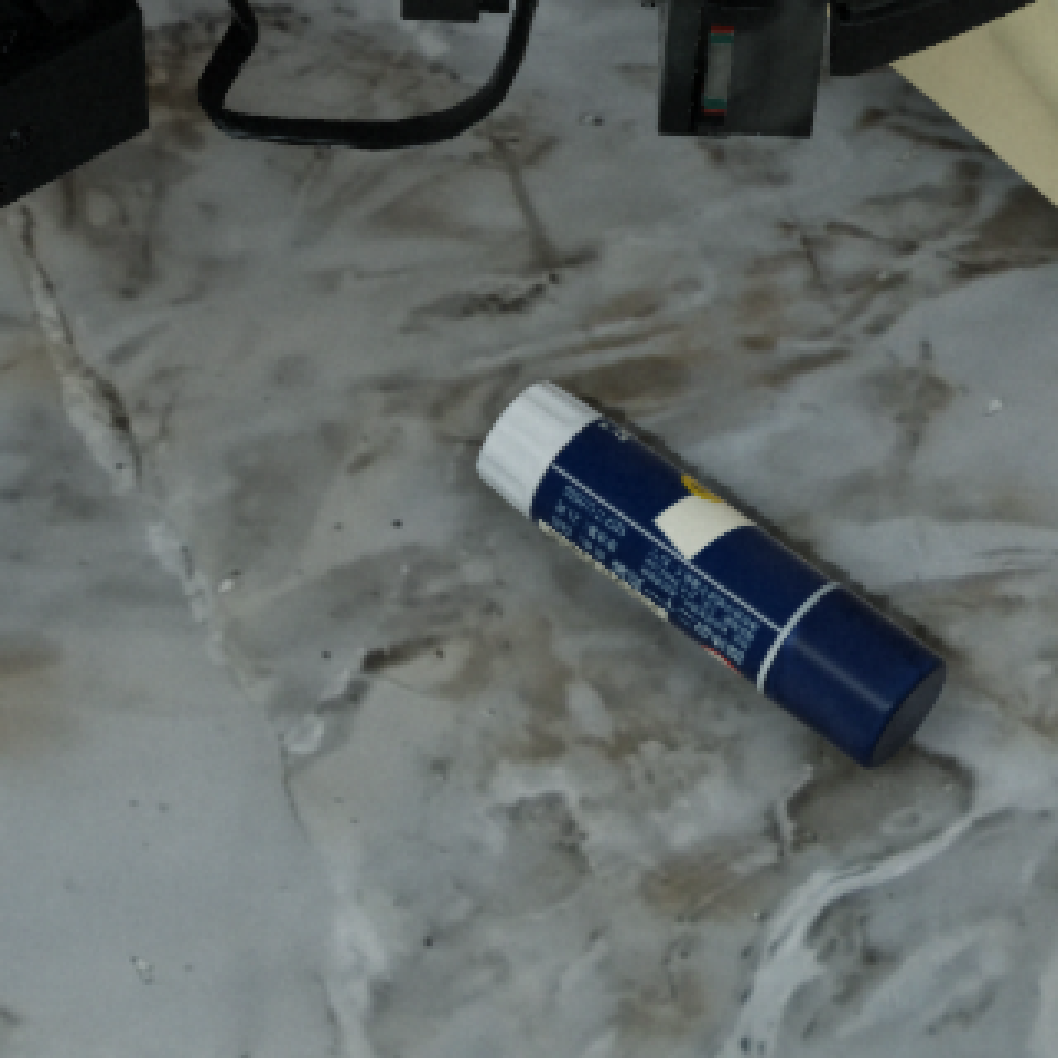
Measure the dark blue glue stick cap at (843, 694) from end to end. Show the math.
Physical span ~ 2.6 cm
Opposite edges: (815, 733), (895, 623)
Span in pixels = sqrt((895 - 815)**2 + (733 - 623)**2) = 136 px
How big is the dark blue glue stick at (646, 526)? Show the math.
Physical span ~ 7.1 cm
Opposite edges: (498, 420), (790, 630)
Span in pixels = sqrt((790 - 498)**2 + (630 - 420)**2) = 360 px
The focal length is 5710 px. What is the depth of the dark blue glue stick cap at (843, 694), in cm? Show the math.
Distance from the camera = focal length * physical span / span in pixels = 5710 * 2.6 / 136 = 109.2 cm
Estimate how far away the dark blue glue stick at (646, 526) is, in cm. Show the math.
Distance from the camera = focal length * physical span / span in pixels = 5710 * 7.1 / 360 = 112.6 cm
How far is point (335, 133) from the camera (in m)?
0.989
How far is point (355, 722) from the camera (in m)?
1.089
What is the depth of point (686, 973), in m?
1.068
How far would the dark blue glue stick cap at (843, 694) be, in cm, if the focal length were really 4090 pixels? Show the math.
Distance from the camera = focal length * physical span / span in pixels = 4090 * 2.6 / 136 = 78.2 cm
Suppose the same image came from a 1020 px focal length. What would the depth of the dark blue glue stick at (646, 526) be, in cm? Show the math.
Distance from the camera = focal length * physical span / span in pixels = 1020 * 7.1 / 360 = 20.1 cm
